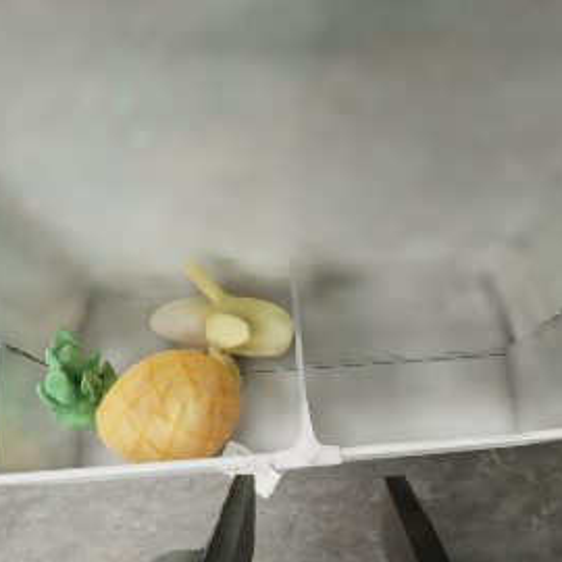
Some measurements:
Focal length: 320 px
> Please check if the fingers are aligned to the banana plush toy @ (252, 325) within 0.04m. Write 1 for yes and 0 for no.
0
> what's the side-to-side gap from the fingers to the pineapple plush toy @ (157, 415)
Left: 10.0cm.
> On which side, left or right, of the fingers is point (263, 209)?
Left.
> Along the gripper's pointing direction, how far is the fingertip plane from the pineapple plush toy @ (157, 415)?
11.2cm.
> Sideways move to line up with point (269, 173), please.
Left: 2.9cm.
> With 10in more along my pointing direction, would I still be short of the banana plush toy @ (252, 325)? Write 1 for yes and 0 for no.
0
